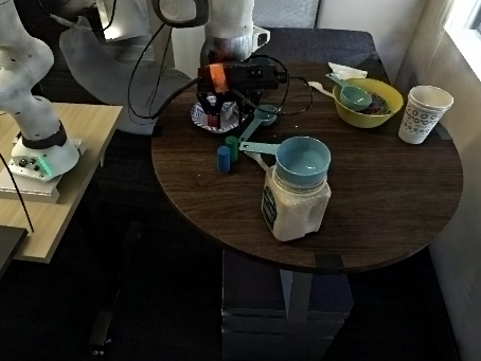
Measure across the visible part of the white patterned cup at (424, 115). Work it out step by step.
Physical size ≈ 8.0 cm
Opposite edges: (408, 102), (435, 124)
Apparent size = √((435 - 408)² + (124 - 102)²) = 35 px
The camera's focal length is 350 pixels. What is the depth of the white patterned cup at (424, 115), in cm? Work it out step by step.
Depth = focal length · physical size / apparent size = 350 · 8.0 / 35 = 80.0 cm
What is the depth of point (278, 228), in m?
0.659
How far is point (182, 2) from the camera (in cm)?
57.4
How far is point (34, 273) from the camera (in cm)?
183.2
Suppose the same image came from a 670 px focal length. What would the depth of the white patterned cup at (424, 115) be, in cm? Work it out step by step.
Depth = focal length · physical size / apparent size = 670 · 8.0 / 35 = 153.1 cm
